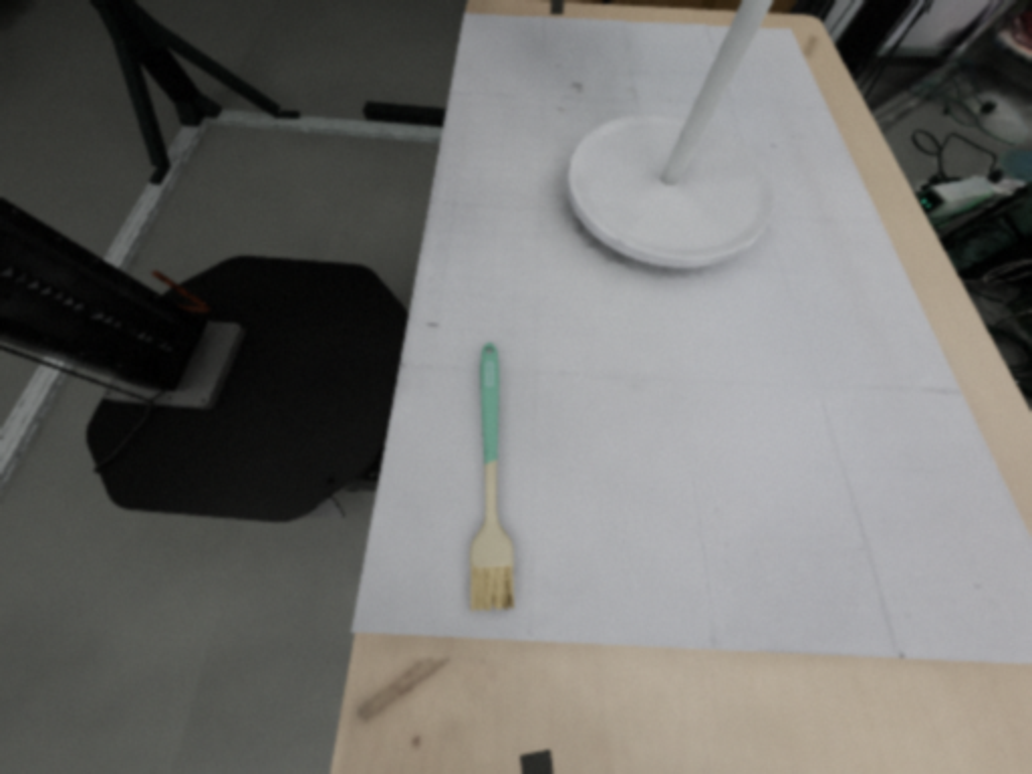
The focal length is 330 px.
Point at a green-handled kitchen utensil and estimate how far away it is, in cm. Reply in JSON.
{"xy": [494, 565], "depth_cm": 22.8}
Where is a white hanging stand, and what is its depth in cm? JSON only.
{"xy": [635, 204], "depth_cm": 32.1}
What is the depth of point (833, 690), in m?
0.230
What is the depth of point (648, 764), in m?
0.214
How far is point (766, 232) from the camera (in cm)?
35.0
